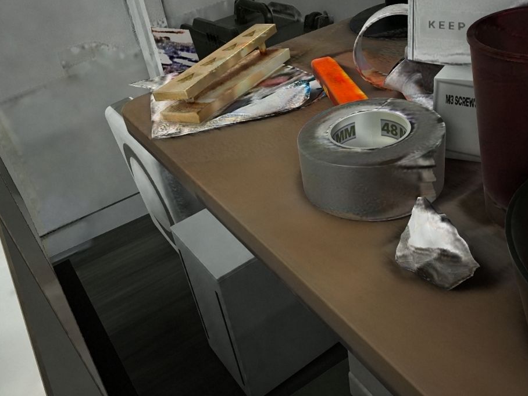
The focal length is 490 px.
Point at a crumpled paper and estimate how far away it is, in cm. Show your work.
Location: (430, 246)
Edges: (405, 228), (479, 266)
Size in the image = √((479 − 405)² + (266 − 228)²) = 83 px
Physical size ≈ 4.9 cm
Distance from the camera = focal length × physical size ÷ size in the image = 490 × 4.9 ÷ 83 = 28.9 cm
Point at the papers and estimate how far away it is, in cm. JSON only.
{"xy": [260, 102], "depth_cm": 56.4}
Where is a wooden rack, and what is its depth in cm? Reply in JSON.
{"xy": [198, 92], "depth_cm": 55.3}
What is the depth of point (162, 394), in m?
1.17
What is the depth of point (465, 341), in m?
0.27
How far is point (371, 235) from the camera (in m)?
0.35
